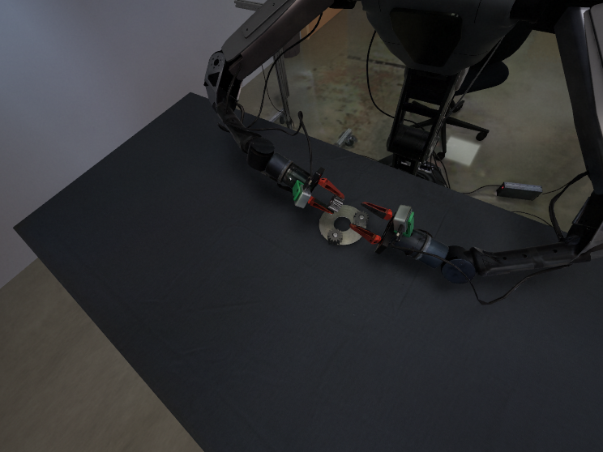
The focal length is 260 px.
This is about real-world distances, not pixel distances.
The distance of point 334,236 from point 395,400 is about 39.0 cm.
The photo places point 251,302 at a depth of 67.6 cm.
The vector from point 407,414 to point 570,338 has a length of 38.8 cm.
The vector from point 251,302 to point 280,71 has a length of 151.6 cm.
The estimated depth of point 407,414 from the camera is 52.1 cm.
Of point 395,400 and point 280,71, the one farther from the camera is point 280,71.
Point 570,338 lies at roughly 55.1 cm from the camera.
